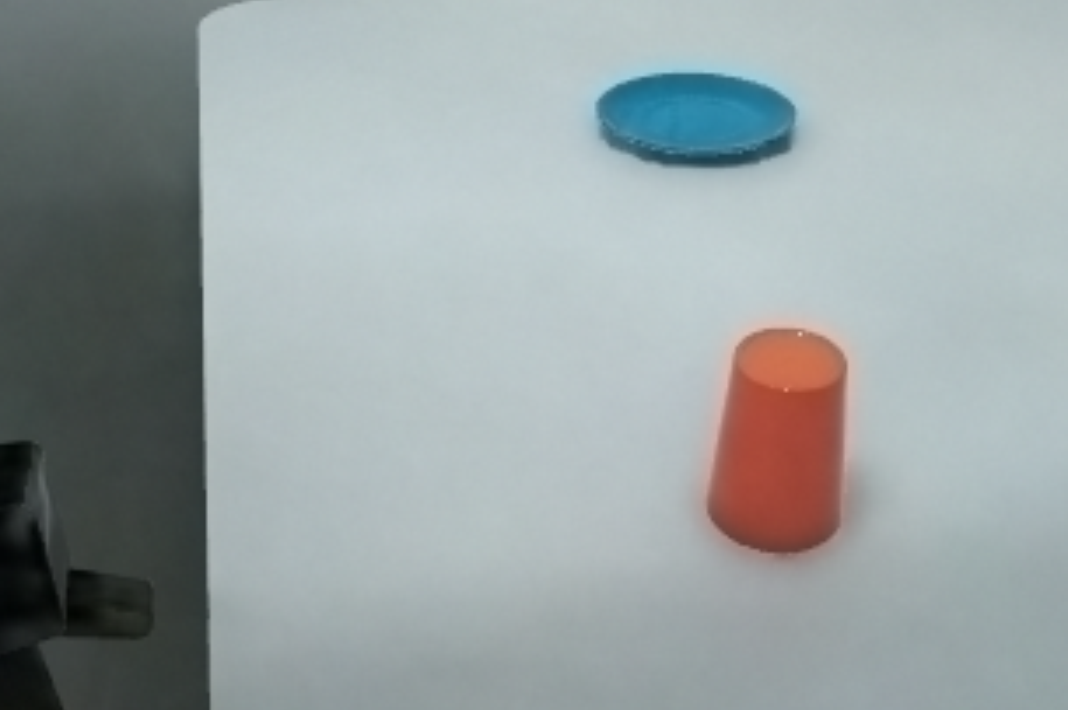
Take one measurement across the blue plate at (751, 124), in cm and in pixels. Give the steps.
Actual size ≈ 9.9 cm
Edge pixels: (595, 113), (797, 113)
Apparent size = 797 - 595 = 202 px
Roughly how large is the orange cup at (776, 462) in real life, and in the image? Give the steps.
Actual size ≈ 6.3 cm
Edge pixels: (771, 552), (784, 328)
Apparent size = √((784 - 771)² + (552 - 328)²) = 224 px
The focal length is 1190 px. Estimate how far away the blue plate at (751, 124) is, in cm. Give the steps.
Distance from the camera = focal length · actual size / apparent size = 1190 · 9.9 / 202 = 58.3 cm
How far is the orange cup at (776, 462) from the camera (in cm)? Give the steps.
Distance from the camera = focal length · actual size / apparent size = 1190 · 6.3 / 224 = 33.5 cm
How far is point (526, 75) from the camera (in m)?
0.649
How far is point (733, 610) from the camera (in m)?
0.318
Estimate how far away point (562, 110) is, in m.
0.608
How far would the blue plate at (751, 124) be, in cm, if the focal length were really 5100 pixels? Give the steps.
Distance from the camera = focal length · actual size / apparent size = 5100 · 9.9 / 202 = 250.0 cm
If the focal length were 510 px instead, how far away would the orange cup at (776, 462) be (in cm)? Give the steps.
Distance from the camera = focal length · actual size / apparent size = 510 · 6.3 / 224 = 14.3 cm
